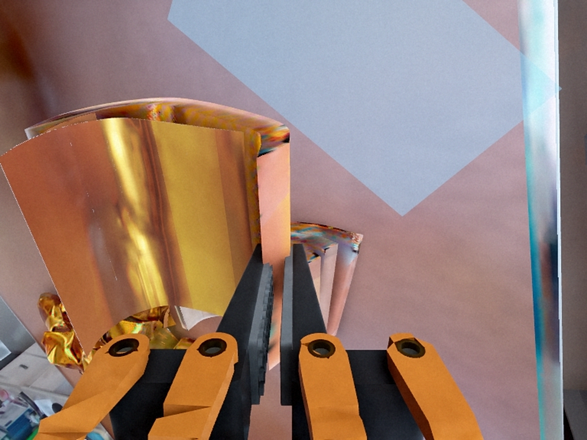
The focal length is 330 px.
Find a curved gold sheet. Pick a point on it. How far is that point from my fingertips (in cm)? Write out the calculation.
Where the fingertips would meet: pixel (280, 269), depth ≈ 14.2 cm
Curved gold sheet: pixel (176, 227), depth ≈ 15.6 cm
Forward = object depth - fingertip depth = 15.6 - 14.2 = 1.4 cm
Right of the fingertips ≈ -4.9 cm
Down from the fingertips ≈ -1.8 cm
Total distance = sqrt(forward^2 + right^2 + down^2) = sqrt(1.4^2 + (-4.9)^2 + (-1.8)^2) = 5.4 cm
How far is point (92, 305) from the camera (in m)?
0.166
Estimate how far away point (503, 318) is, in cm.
23.6
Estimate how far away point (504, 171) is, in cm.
19.2
